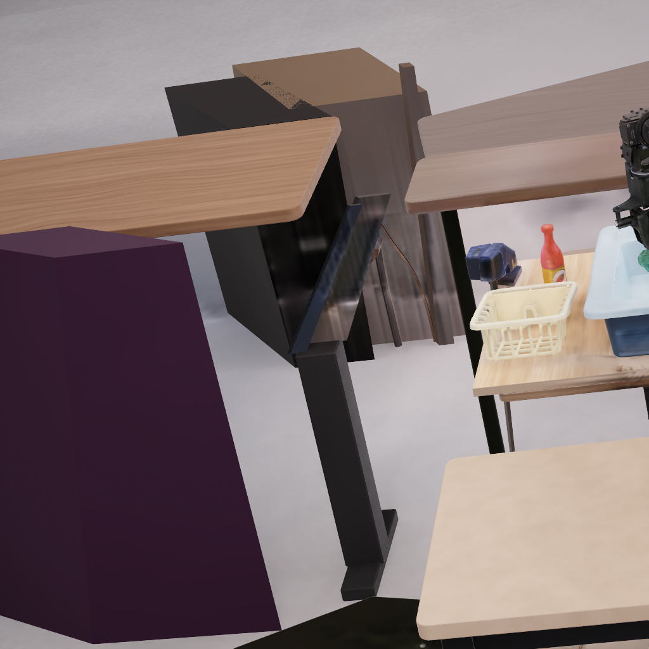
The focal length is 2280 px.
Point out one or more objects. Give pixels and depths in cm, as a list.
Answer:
- blue clamp (492,261): 322.3 cm
- red ketchup bottle (549,257): 319.5 cm
- dish rack (509,314): 316.6 cm

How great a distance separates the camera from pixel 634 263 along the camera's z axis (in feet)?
10.358

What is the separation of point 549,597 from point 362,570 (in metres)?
1.399

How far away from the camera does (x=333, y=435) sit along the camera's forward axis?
3.889m

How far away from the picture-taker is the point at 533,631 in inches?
102.82

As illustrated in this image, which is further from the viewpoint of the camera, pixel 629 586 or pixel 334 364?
pixel 334 364

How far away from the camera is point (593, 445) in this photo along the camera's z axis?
113.66 inches

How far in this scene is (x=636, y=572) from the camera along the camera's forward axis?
2.606 m

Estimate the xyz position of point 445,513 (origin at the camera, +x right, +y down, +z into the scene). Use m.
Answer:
(0.150, 0.233, 2.814)

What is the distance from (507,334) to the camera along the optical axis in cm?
302.6

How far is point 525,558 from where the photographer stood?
8.802 ft

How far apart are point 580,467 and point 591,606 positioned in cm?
31.5

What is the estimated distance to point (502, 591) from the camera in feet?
8.622

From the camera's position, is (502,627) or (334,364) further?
(334,364)

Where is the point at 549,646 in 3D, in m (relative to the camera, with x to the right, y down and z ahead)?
(0.258, 0.370, 2.618)

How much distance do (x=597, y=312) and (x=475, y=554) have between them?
427mm

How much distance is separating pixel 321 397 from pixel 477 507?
107.2 cm
